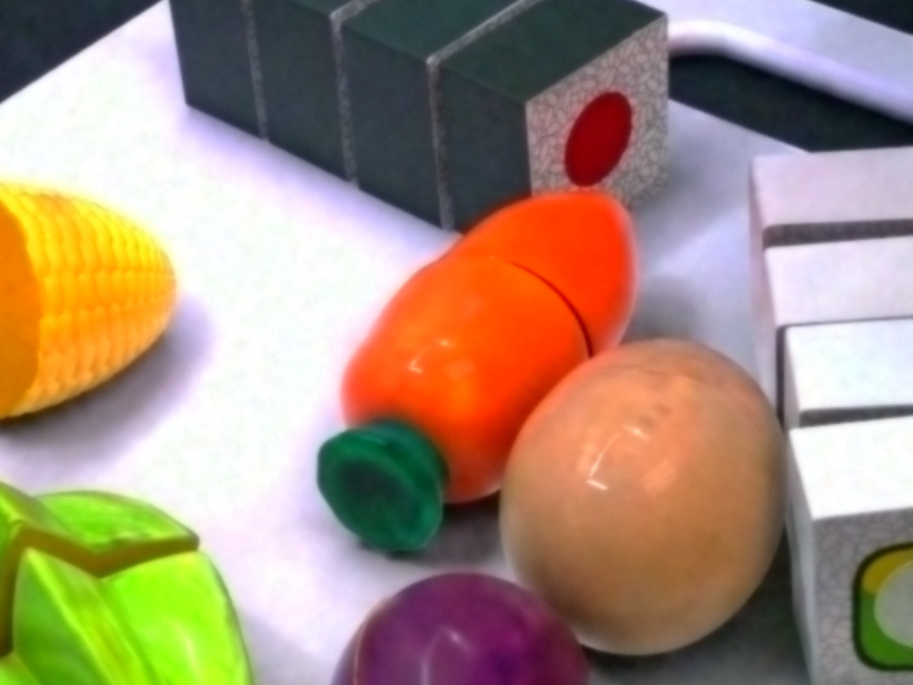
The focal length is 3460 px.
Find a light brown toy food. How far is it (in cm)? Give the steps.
Pixel: (604, 487)
Opposite edges: (534, 409), (744, 605)
Apparent size = √((744 - 534)² + (605 - 409)²) = 287 px
Physical size ≈ 4.2 cm
Distance from the camera = focal length · physical size / apparent size = 3460 · 4.2 / 287 = 50.6 cm
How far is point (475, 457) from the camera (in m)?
0.55
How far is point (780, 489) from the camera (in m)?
0.52
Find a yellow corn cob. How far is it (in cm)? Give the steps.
Pixel: (71, 268)
Opposite edges: (50, 188), (50, 405)
Apparent size = 405 - 188 = 217 px
Physical size ≈ 3.7 cm
Distance from the camera = focal length · physical size / apparent size = 3460 · 3.7 / 217 = 59.0 cm
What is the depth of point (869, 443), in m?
0.51
